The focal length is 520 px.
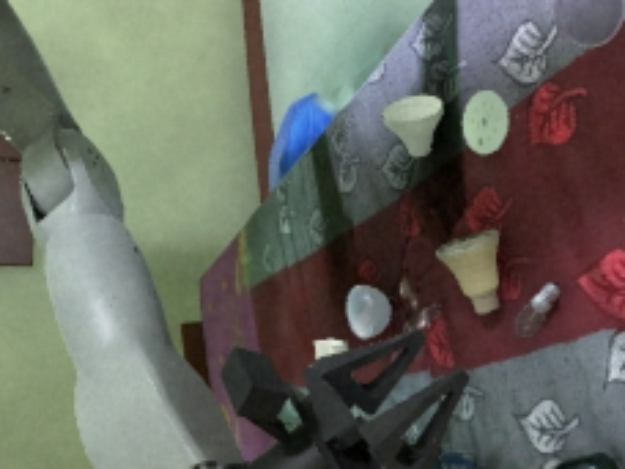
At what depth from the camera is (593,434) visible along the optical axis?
0.341m

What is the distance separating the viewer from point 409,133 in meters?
0.458

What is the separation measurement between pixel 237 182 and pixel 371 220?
5.700 feet

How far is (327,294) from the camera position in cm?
71.0

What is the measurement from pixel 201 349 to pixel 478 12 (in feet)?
3.872

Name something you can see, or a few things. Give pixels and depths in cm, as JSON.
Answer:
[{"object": "transparent dome", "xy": [579, 9], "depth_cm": 29.1}]

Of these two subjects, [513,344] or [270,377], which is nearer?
[270,377]

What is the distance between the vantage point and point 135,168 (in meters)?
2.086

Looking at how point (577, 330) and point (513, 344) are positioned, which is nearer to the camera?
point (577, 330)

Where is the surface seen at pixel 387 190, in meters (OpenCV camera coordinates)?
(0.083, -0.048, 0.567)

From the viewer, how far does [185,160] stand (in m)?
2.191

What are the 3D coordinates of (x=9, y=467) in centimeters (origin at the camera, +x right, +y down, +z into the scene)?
(-112.6, 94.0, 161.4)

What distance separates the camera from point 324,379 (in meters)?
0.358

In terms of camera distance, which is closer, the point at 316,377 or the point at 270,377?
the point at 270,377

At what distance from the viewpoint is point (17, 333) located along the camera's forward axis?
1.746 m

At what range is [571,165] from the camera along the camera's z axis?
347 millimetres

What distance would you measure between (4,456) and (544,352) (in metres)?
1.977

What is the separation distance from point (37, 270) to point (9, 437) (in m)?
0.669
